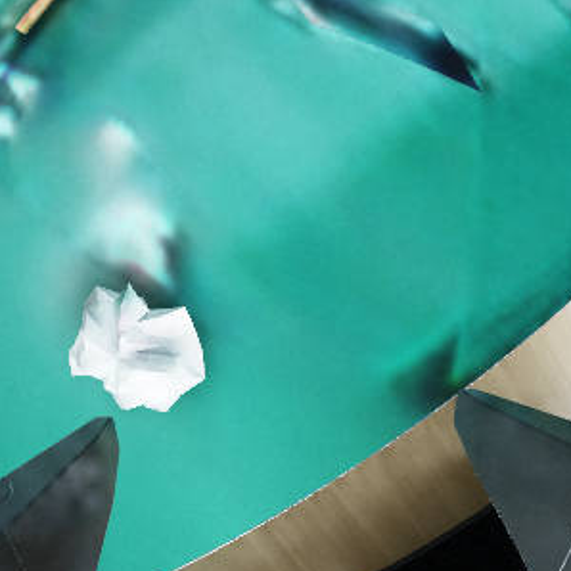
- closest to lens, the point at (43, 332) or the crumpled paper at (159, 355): The crumpled paper at (159, 355).
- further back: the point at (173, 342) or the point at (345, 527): The point at (345, 527).
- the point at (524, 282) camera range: 241 mm.
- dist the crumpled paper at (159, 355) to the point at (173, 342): 14 mm.
